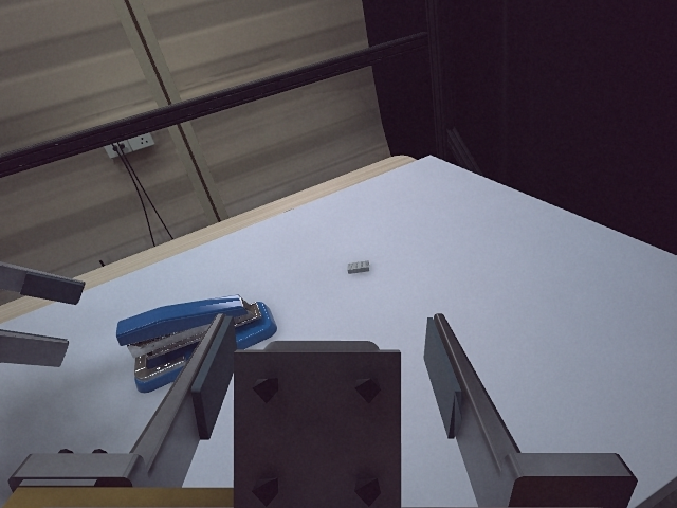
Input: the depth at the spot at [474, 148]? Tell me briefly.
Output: 5.8 feet from the camera.
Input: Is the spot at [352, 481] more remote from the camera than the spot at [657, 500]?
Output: No.
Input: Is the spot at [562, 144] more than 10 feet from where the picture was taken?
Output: No.
